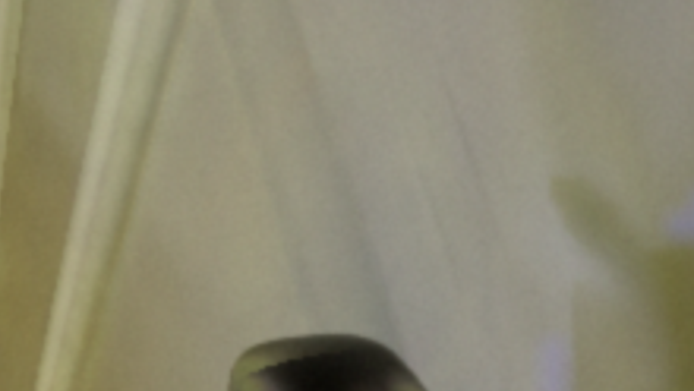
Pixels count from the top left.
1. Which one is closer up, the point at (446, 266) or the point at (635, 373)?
point at (635, 373)
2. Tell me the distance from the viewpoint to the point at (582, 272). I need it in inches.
7.6
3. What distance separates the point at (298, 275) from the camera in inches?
12.2
